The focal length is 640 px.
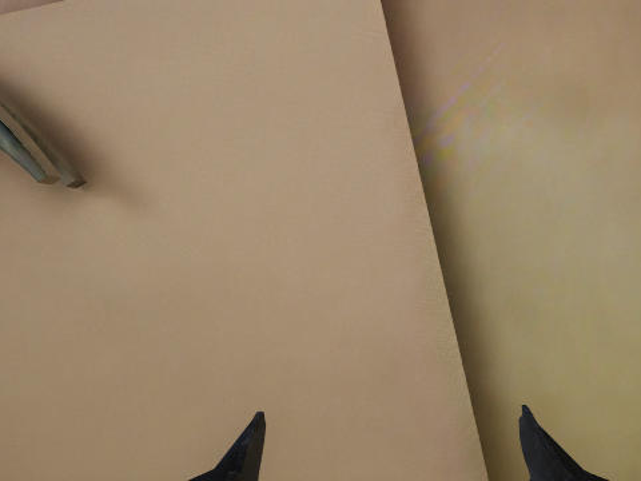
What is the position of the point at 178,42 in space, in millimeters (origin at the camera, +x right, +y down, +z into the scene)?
(-49, -69, 225)

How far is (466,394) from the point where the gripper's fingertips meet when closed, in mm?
71

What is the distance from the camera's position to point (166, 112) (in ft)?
0.739

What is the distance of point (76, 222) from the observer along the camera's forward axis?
22.8 cm

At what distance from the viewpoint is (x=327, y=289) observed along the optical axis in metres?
0.223

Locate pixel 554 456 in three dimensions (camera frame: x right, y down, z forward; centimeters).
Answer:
(4.8, 4.4, 12.8)

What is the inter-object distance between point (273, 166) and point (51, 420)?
0.387 feet

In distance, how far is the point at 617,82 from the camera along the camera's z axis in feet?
0.769

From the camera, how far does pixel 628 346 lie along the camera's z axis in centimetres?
23.5

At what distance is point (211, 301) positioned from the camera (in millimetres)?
225

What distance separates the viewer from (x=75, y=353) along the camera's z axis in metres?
0.228

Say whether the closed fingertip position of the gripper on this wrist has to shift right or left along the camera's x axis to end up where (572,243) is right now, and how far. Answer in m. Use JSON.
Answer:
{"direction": "right", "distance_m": 0.078}

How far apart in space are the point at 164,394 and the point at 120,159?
84 millimetres

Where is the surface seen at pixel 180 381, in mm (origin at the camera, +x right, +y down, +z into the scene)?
(-49, 49, 226)

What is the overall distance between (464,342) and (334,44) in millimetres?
119

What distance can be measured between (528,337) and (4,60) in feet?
0.699

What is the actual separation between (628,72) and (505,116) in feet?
0.163

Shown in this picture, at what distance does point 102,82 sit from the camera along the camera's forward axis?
0.743 feet

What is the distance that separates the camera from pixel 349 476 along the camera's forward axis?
8.78 inches

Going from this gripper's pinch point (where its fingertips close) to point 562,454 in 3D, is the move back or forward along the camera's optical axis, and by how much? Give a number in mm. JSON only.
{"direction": "back", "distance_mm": 28}

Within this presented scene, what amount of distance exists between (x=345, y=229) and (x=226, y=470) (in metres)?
0.109

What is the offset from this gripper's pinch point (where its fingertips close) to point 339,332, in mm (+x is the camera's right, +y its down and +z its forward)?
(-11, -11, 64)
